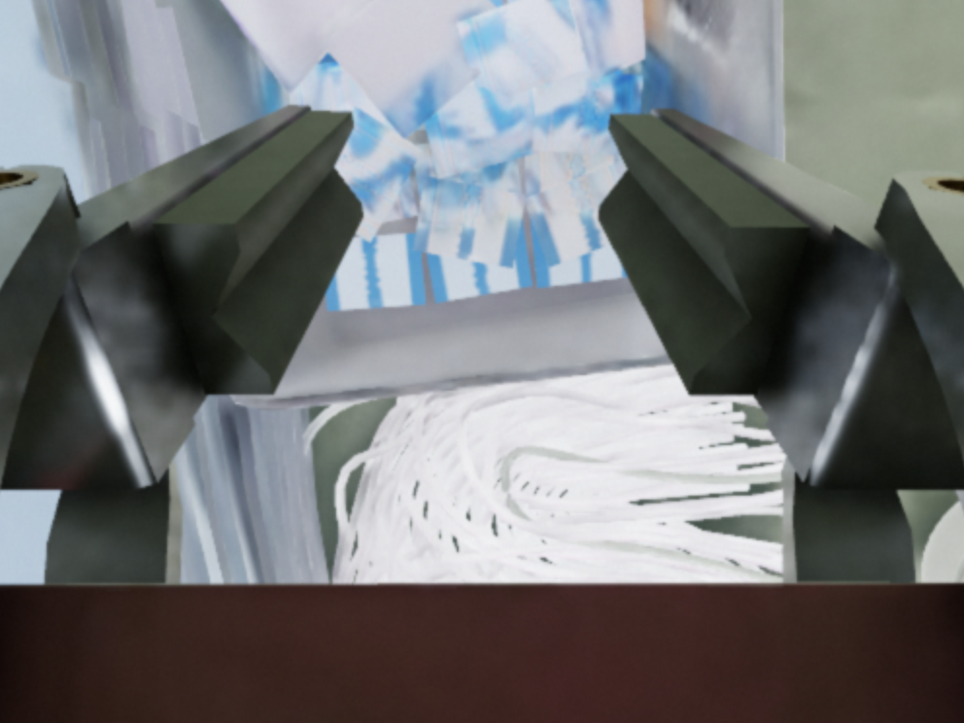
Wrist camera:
In order to align with the small wrapped packet at pixel (582, 103), should the arm translate left or right? Use a full sentence.
Answer:
The side of the gripper that the small wrapped packet at pixel (582, 103) is on is the right.
the point at (467, 523) less than 92 mm from the end effector fingertips
Reply YES or NO.
Answer:
NO
How deep is the small wrapped packet at pixel (582, 103) relative to the fingertips, in the gripper's pointing direction, in millimeters? Use a full sentence.
Answer:
Measured along the approach axis, the fingertips are short of the small wrapped packet at pixel (582, 103) by 66 mm.
